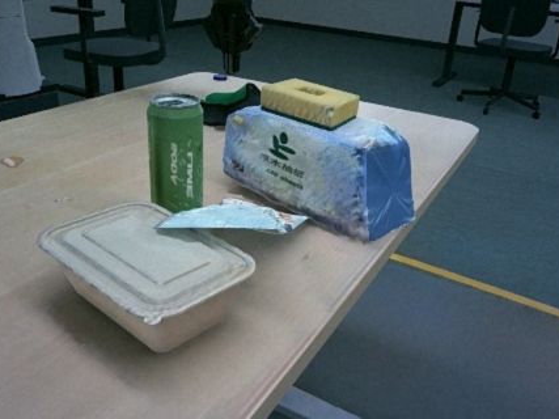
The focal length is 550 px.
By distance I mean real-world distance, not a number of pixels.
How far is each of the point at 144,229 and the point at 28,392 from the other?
0.530ft

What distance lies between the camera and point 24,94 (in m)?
1.071

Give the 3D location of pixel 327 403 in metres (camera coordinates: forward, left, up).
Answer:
(1.346, -0.119, -0.479)

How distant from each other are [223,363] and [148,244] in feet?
0.396

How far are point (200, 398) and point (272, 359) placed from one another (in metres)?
0.069

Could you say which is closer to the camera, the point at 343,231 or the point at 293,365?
the point at 293,365

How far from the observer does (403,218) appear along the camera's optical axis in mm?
671

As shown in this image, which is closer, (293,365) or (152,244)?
(293,365)

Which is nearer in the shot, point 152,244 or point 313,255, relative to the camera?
point 152,244

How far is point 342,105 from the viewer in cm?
63.4

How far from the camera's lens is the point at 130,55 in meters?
2.768

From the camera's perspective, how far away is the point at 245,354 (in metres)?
0.444

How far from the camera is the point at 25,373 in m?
0.411

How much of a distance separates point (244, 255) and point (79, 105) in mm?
709

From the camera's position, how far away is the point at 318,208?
2.111 feet

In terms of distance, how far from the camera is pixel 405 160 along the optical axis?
66.0cm

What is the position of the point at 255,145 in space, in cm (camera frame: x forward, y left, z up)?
(67.8, 2.9, 7.9)
